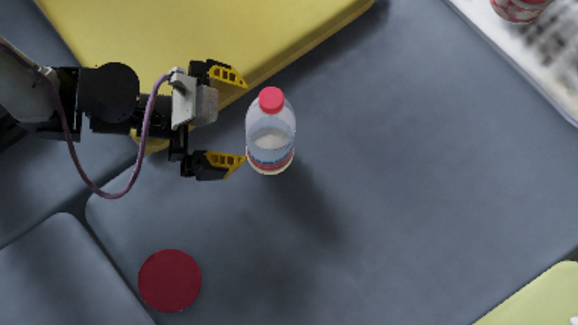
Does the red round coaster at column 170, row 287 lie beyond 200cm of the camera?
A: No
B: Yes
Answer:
A
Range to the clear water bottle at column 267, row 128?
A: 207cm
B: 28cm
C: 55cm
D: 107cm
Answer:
D
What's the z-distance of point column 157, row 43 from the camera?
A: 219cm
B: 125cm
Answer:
B
